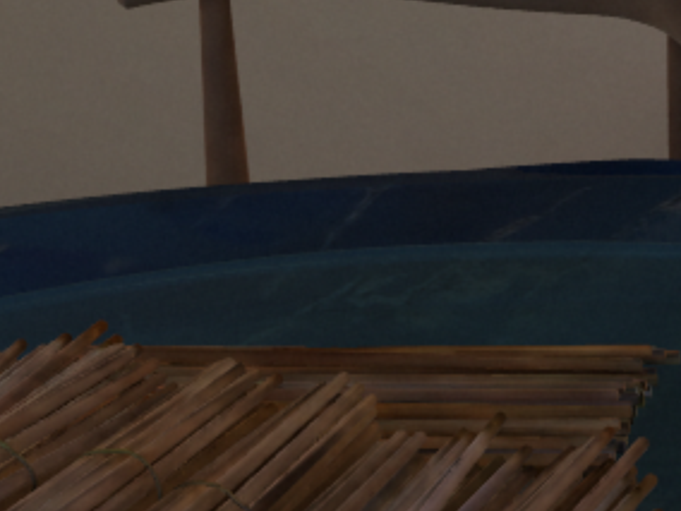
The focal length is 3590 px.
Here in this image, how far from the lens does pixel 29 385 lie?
4.451ft

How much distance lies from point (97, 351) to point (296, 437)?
0.295ft

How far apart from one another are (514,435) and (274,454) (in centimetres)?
16.7

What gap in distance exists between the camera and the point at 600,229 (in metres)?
1.81

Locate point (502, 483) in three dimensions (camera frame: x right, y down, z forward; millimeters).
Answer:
(59, 83, 1306)

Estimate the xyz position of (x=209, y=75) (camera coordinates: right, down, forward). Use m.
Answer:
(-0.096, -0.132, 2.620)

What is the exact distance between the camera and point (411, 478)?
134.9cm

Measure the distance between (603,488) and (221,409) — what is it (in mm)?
156

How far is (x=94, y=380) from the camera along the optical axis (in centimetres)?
134.1

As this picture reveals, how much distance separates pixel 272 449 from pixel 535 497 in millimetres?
110

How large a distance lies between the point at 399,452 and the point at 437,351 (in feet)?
0.70

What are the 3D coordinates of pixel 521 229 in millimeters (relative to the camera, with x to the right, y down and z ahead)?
(92, -13, 1817)

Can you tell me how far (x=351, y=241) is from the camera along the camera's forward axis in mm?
1820

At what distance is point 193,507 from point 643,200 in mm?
633

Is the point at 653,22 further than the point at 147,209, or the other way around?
the point at 653,22

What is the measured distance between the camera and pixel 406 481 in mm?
1345

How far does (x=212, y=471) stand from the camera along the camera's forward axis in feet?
4.24

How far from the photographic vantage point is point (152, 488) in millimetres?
1267

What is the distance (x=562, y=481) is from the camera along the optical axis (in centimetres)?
128.3
